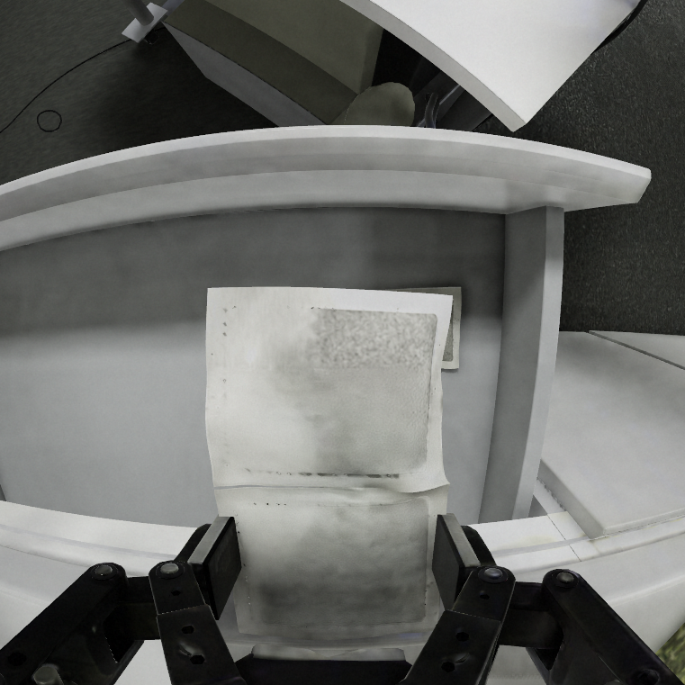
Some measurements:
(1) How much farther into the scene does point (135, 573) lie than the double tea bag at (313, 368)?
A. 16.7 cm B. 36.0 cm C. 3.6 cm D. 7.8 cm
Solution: D. 7.8 cm
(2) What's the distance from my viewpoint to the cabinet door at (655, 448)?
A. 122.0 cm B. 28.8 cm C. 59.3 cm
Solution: B. 28.8 cm
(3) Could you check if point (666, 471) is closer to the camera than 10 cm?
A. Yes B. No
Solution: B. No
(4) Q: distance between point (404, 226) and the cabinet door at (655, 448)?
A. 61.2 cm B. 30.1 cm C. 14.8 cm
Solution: B. 30.1 cm
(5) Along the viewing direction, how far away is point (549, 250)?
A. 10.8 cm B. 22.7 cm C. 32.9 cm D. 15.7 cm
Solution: B. 22.7 cm
